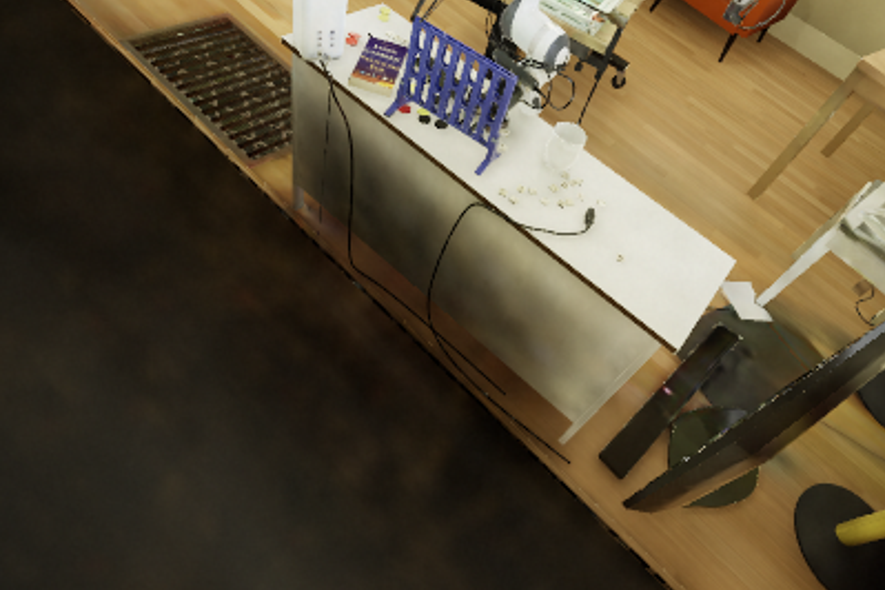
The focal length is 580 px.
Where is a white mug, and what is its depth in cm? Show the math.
Pixel: (566, 136)
Endpoints: (552, 170), (575, 124)
Span in the image = √((575 − 552)² + (170 − 124)²) = 51 px
Physical span ≈ 12.4 cm
Distance from the camera = focal length × physical span ÷ span in the image = 580 × 12.4 ÷ 51 = 141.0 cm
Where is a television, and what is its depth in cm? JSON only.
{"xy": [713, 469], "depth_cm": 126.8}
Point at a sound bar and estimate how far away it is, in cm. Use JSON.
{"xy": [704, 360], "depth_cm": 195.6}
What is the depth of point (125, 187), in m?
1.766
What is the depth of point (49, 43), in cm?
203.7
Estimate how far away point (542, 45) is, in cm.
136.1
